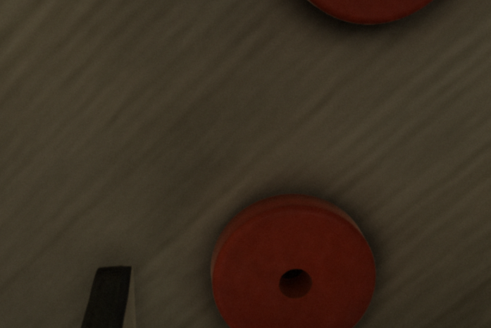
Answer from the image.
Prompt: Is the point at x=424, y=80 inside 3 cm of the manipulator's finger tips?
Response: nope

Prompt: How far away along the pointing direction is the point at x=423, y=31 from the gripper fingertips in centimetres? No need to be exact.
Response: about 1 cm

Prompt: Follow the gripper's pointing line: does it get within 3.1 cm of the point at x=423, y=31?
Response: nope

